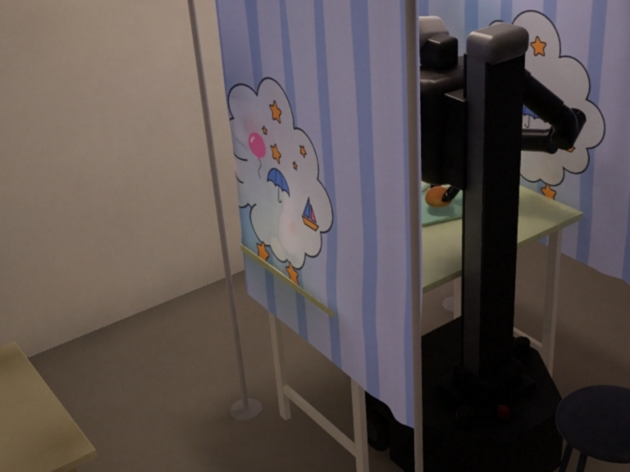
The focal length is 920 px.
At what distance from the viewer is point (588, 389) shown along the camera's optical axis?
9.013 feet

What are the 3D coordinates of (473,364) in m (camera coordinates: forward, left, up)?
(2.916, -0.505, -0.408)

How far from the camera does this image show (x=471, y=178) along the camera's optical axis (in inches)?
103.08

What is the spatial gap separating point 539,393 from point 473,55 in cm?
118.6

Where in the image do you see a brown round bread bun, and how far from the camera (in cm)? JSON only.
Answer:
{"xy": [434, 195], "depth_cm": 315.8}

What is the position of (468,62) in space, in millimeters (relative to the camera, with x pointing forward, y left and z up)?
(2465, -413, 466)

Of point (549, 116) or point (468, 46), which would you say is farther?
point (549, 116)

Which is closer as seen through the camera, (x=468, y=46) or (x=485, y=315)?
(x=468, y=46)

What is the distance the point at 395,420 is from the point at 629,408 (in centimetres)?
74.4

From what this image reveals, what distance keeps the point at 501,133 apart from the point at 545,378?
954 mm

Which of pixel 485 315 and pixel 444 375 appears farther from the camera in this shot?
pixel 444 375

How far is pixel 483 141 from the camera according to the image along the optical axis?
99.42 inches

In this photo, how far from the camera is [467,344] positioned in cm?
290.5

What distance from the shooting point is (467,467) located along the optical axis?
2928 millimetres

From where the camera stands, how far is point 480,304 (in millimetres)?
2787

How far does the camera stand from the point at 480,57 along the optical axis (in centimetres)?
242.0

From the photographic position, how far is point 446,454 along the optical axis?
2936 millimetres

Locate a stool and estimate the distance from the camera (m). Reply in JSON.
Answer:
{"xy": [586, 423], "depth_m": 2.614}

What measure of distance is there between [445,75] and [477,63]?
171 mm
